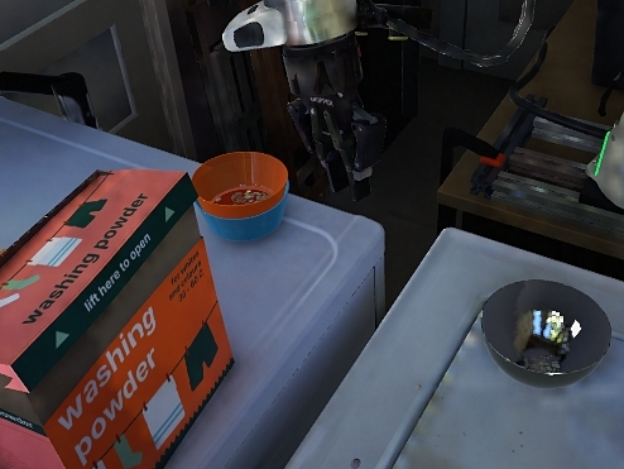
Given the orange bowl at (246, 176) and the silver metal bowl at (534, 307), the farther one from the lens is the orange bowl.
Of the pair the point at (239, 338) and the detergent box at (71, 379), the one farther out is the point at (239, 338).
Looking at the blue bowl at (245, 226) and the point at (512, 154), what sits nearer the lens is the blue bowl at (245, 226).
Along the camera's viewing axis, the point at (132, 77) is 180.0 cm out.
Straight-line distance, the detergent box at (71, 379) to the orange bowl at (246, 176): 47.9 cm.
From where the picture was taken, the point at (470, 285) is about 87.5 cm away.
